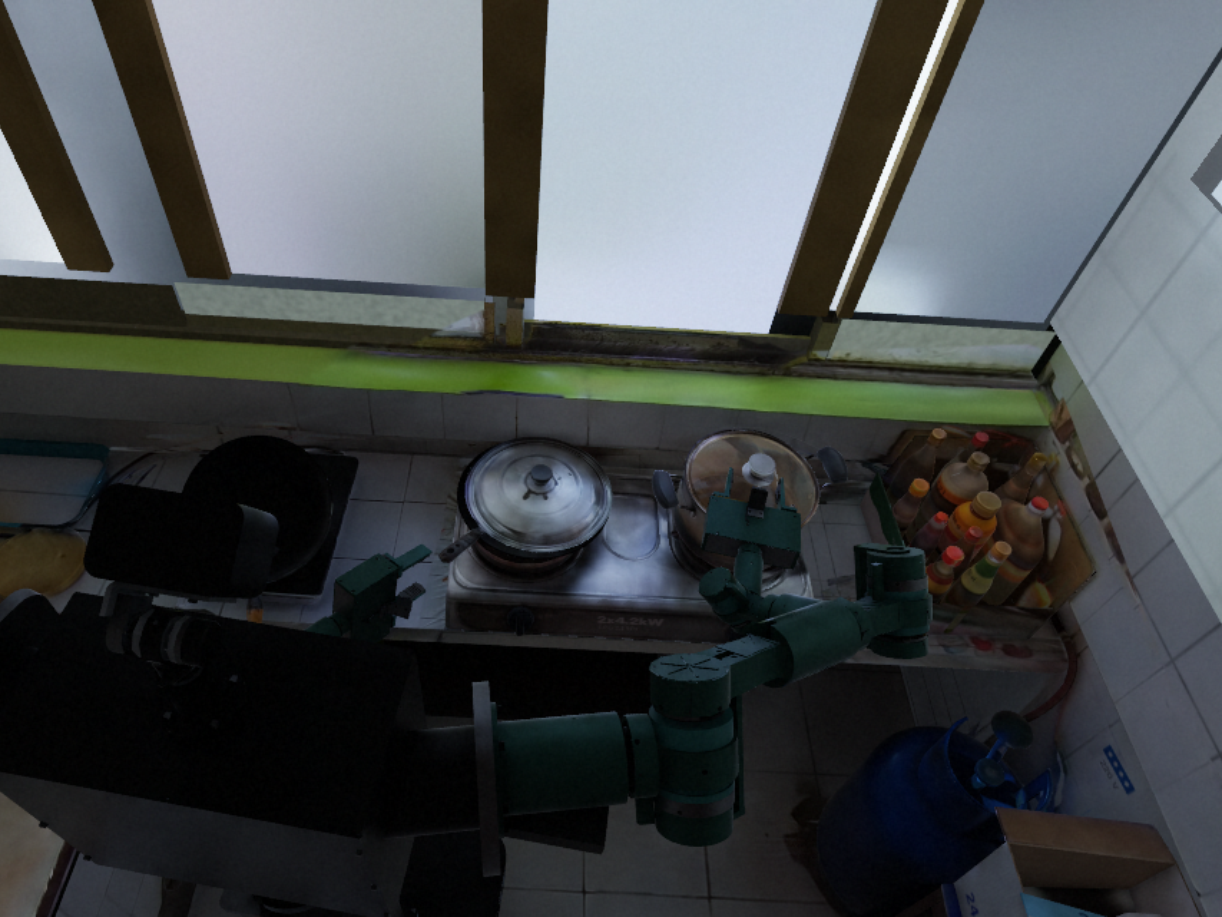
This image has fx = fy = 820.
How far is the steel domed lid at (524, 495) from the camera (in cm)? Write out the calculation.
Physical span ≈ 28.7 cm
Edge pixels: (465, 495), (611, 495)
Span in pixels = 611 - 465 = 146 px
Depth = focal length × physical span / span in pixels = 820 × 28.7 / 146 = 161.2 cm
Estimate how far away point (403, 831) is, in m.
0.713
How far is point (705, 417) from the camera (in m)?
1.649
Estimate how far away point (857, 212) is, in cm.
143.8
